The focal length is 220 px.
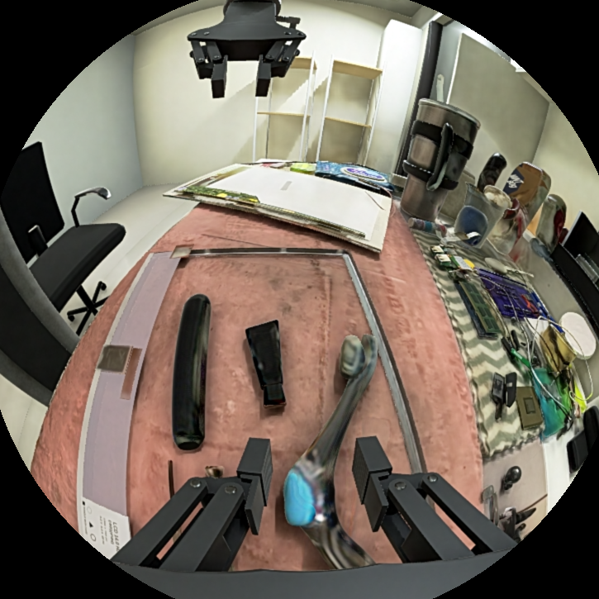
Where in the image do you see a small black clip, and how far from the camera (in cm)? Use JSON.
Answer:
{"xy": [500, 387], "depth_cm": 11.0}

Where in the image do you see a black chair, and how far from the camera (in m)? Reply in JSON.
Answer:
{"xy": [69, 263], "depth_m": 0.531}

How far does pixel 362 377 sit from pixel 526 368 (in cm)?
18.9

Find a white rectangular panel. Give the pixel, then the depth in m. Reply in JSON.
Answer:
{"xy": [297, 200], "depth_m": 0.268}

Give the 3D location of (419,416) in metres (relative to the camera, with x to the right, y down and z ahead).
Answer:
(0.071, 0.069, 0.105)

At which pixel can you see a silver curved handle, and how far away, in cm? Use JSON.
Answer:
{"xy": [314, 484], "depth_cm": 6.8}

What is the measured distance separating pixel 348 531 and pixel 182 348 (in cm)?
12.9

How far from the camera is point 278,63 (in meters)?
0.088

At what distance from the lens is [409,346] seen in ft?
0.462

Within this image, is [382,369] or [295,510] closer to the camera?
[295,510]

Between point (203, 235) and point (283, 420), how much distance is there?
0.637 feet

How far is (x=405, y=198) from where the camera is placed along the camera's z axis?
324mm

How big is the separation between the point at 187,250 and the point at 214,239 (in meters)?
0.037

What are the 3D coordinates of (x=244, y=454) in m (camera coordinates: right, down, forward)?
(-0.019, 0.051, 0.059)

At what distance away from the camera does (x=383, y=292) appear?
0.177 m

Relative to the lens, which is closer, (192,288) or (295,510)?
(295,510)

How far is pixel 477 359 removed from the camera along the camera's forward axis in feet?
0.435

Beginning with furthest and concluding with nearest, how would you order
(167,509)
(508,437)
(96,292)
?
(96,292)
(508,437)
(167,509)

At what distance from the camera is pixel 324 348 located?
0.135 meters

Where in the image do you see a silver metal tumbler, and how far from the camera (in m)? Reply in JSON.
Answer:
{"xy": [430, 149], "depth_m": 0.233}

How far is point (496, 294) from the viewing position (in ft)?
0.633

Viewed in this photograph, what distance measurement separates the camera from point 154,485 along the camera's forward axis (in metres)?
0.065
